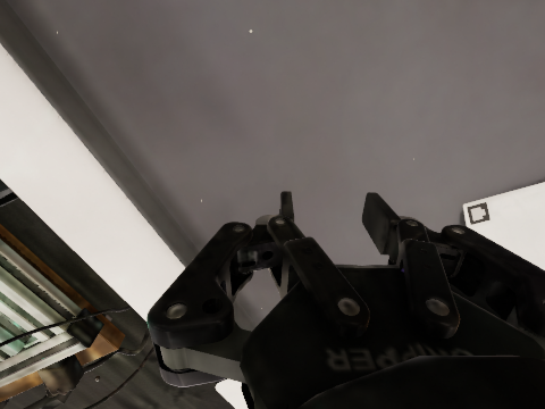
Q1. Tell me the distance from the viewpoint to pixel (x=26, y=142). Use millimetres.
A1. About 242 mm.

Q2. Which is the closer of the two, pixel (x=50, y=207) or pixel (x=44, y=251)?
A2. Pixel (x=50, y=207).

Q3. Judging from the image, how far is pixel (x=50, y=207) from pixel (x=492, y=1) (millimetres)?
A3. About 426 mm.

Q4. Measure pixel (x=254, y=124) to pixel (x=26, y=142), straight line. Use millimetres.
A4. About 201 mm.

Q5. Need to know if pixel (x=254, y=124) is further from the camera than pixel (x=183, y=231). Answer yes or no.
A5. No.

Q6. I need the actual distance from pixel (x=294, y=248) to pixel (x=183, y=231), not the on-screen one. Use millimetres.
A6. About 209 mm.

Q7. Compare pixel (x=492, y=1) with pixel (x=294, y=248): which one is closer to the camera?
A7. Pixel (x=294, y=248).

